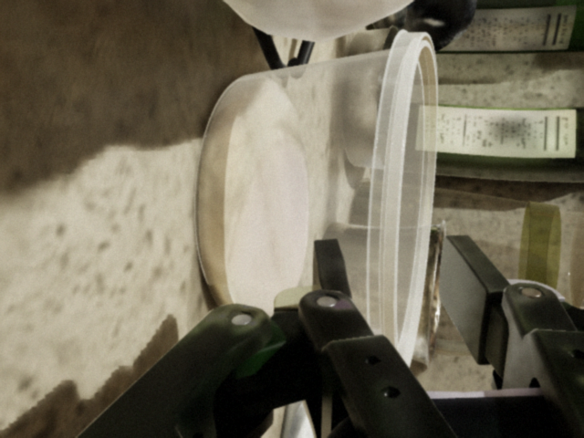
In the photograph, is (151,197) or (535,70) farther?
(535,70)

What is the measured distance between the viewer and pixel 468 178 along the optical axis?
542 mm

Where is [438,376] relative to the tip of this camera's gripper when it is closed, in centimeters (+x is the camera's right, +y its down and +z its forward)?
(10.1, 12.6, 32.4)

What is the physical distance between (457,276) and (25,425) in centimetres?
11.8

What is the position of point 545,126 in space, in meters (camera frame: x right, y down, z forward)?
(0.216, -0.079, 0.475)

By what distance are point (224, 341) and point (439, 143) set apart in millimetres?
426

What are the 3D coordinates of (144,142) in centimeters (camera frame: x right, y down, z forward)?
(-4.6, -2.4, 17.5)

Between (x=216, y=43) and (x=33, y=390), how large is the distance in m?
0.140

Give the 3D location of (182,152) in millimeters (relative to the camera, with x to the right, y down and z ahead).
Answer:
(-39, -24, 198)

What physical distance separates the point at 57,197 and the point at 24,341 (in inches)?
1.42

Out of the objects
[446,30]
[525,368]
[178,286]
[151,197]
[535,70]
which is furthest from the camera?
[535,70]

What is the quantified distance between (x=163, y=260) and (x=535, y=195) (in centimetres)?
42.8

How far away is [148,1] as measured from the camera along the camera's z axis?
171 millimetres

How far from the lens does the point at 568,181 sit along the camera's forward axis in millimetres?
499

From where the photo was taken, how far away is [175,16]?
0.187 m

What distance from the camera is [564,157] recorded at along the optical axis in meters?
0.467

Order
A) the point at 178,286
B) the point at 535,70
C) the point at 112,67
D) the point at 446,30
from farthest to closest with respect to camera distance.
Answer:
the point at 535,70, the point at 446,30, the point at 178,286, the point at 112,67

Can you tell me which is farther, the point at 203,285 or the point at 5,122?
the point at 203,285

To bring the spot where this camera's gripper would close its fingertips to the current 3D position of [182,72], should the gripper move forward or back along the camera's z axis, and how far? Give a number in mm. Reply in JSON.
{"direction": "forward", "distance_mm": 22}

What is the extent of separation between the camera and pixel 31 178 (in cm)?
13.2

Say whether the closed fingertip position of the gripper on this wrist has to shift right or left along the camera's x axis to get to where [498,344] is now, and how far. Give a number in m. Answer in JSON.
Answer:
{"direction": "right", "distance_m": 0.018}

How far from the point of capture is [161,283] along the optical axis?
191mm

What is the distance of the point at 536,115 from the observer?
0.480 m

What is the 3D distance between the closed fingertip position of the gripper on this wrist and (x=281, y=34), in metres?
0.089

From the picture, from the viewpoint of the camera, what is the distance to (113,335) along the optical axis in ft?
0.551

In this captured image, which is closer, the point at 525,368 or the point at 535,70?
the point at 525,368

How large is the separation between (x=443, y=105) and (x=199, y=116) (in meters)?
0.354
